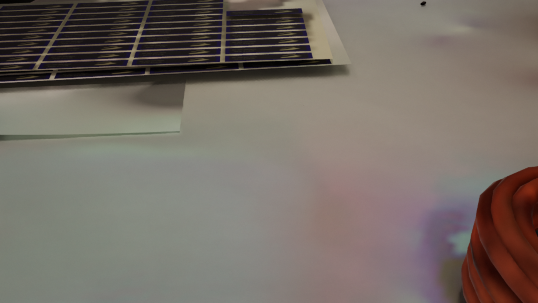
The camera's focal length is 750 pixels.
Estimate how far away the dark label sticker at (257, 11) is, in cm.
50.3
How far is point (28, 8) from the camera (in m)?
0.54
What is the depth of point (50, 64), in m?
0.44
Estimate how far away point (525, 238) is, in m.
0.23
